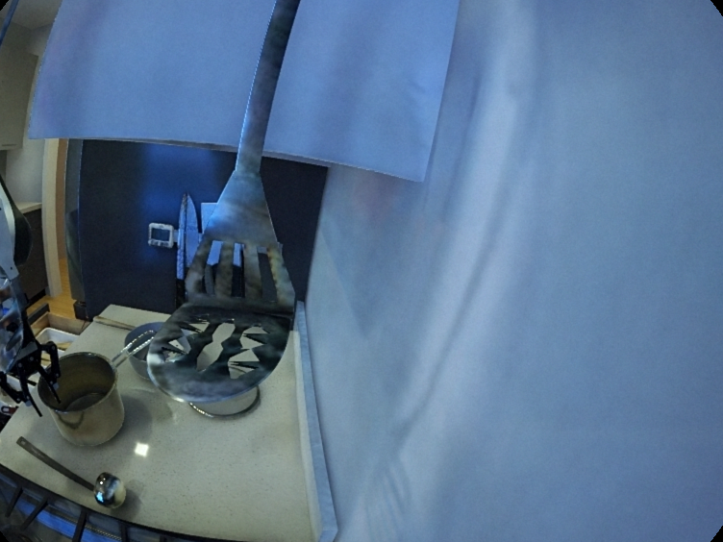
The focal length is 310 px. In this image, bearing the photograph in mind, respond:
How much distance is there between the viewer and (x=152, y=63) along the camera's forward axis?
139 mm

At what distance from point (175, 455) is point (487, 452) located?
0.541 metres

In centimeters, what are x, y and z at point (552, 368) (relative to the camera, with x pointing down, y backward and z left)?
(3.5, -9.0, -6.8)

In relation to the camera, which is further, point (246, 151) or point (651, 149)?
point (246, 151)

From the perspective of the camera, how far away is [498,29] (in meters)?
0.127

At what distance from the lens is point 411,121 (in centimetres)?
19.6

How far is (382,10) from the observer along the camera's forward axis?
0.161 metres

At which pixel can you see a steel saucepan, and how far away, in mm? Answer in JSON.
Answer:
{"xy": [99, 419], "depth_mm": 335}

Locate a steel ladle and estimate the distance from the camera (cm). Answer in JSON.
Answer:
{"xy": [105, 492], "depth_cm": 23.8}

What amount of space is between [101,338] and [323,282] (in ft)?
2.105

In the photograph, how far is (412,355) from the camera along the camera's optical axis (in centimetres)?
19.9

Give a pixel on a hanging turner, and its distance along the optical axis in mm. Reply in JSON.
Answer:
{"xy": [247, 215], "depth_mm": 142}

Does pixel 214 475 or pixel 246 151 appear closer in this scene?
pixel 246 151

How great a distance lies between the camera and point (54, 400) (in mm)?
332

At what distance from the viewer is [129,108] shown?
14.6cm

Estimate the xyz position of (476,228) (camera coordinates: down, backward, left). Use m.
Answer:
(-0.022, -0.149, -0.059)

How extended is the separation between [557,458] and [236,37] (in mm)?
275

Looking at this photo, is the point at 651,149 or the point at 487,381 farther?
the point at 487,381

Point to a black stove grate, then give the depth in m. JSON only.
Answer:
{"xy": [133, 530], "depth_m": 0.213}

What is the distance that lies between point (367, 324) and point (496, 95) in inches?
9.15

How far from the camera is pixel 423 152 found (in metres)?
0.205
